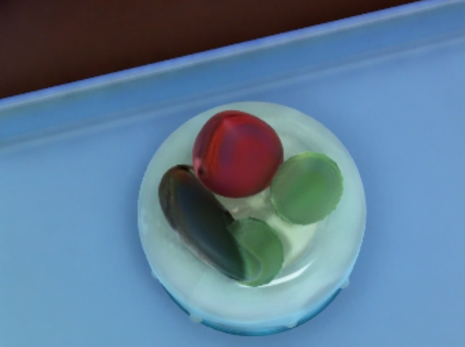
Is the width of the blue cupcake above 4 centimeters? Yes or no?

Yes

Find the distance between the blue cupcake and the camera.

Approx. 35.9 centimeters

